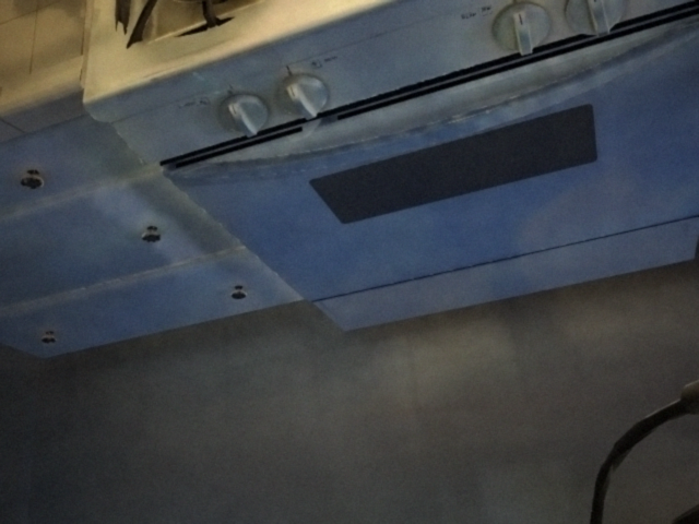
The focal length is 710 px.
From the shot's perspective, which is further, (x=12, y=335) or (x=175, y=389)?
(x=175, y=389)

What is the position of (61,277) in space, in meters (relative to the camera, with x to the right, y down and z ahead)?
(-0.543, 0.030, 1.344)

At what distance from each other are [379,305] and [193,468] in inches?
23.60

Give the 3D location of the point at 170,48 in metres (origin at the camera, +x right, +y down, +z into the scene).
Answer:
(-0.207, -0.247, 0.824)

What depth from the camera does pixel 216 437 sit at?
1645mm

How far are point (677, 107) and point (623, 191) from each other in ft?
0.666

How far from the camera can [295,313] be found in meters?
1.691

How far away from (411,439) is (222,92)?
91.8 centimetres

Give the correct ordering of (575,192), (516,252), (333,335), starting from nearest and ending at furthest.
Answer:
1. (575,192)
2. (516,252)
3. (333,335)

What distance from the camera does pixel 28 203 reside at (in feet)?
3.607

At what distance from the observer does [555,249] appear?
128.2 centimetres

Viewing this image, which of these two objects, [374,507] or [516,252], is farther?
[374,507]

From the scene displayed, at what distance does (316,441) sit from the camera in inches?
61.38

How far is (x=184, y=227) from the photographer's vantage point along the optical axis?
1.215 meters

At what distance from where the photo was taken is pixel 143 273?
4.528 ft

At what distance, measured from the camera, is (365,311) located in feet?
4.844

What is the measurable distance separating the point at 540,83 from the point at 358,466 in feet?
3.099
